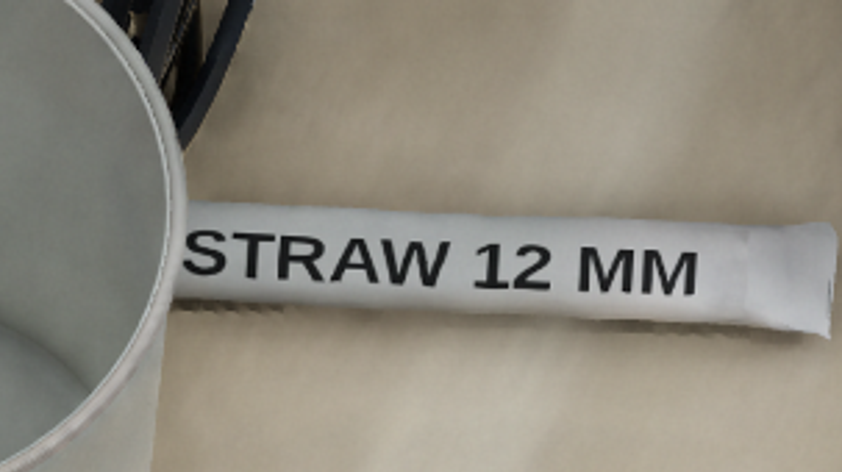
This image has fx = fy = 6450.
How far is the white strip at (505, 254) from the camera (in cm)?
106.4
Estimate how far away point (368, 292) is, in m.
1.059
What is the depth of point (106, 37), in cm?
95.5
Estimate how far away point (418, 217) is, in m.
1.062
